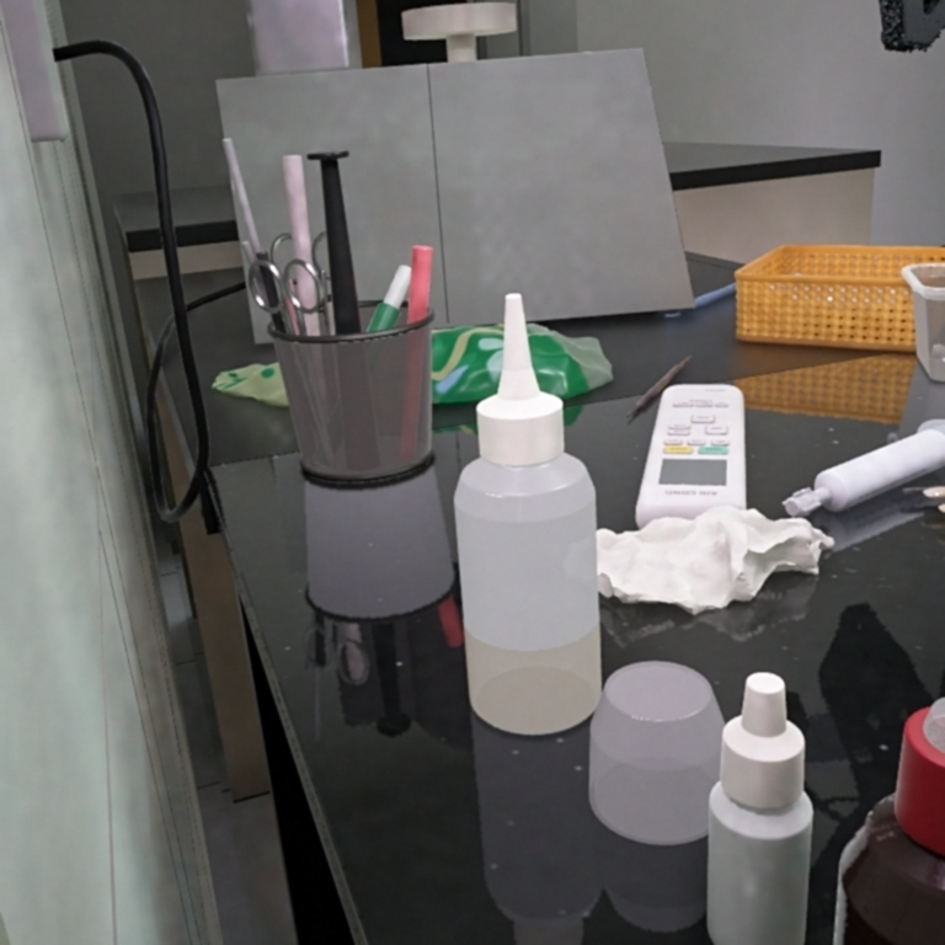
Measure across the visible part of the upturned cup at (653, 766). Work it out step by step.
Actual size ≈ 4.6 cm
Edges: (645, 842), (665, 662)
Apparent size = √((665 - 645)² + (842 - 662)²) = 181 px
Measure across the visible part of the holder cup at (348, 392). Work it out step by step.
Actual size ≈ 7.3 cm
Edges: (288, 402), (431, 380)
Apparent size = √((431 - 288)² + (402 - 380)²) = 145 px
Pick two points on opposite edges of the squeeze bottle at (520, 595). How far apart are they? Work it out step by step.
Actual size ≈ 4.0 cm
Edges: (462, 599), (598, 591)
Apparent size = √((598 - 462)² + (599 - 591)²) = 136 px
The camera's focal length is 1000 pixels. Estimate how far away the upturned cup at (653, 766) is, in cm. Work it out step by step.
Depth = focal length · actual size / apparent size = 1000 · 4.6 / 181 = 25.4 cm
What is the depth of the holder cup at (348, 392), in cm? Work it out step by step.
Depth = focal length · actual size / apparent size = 1000 · 7.3 / 145 = 50.3 cm
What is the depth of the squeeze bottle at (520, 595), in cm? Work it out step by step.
Depth = focal length · actual size / apparent size = 1000 · 4.0 / 136 = 29.4 cm
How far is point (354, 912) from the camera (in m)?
0.241
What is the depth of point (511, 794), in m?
0.274
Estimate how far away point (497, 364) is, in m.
0.616
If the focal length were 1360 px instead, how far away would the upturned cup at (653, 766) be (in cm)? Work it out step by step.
Depth = focal length · actual size / apparent size = 1360 · 4.6 / 181 = 34.6 cm
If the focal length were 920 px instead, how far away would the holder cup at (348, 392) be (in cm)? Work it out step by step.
Depth = focal length · actual size / apparent size = 920 · 7.3 / 145 = 46.3 cm
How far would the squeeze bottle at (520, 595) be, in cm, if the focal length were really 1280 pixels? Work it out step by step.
Depth = focal length · actual size / apparent size = 1280 · 4.0 / 136 = 37.6 cm
